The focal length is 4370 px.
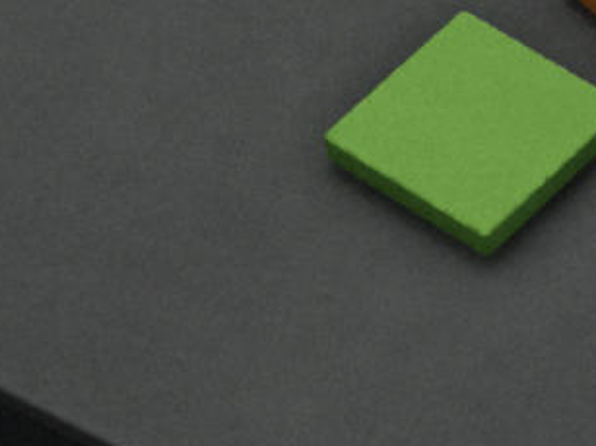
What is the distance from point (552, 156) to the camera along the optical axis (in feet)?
1.717

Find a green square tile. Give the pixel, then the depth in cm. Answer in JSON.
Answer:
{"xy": [437, 115], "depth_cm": 52.9}

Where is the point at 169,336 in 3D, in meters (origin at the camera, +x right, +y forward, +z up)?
(-0.015, 0.518, -0.013)

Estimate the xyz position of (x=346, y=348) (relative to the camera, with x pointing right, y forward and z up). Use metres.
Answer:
(0.006, 0.514, -0.015)

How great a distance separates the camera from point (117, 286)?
1.718 feet

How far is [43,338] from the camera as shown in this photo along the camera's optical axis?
1.704ft

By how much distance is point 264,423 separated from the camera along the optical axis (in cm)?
50.8

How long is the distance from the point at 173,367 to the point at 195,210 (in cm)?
2.4

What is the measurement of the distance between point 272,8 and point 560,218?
5.1cm

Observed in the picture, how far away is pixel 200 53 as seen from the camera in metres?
0.547

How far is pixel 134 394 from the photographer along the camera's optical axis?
0.513 meters

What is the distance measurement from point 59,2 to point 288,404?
0.073 meters

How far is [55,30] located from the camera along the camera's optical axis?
55.2 cm

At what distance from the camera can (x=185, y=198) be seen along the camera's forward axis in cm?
53.1
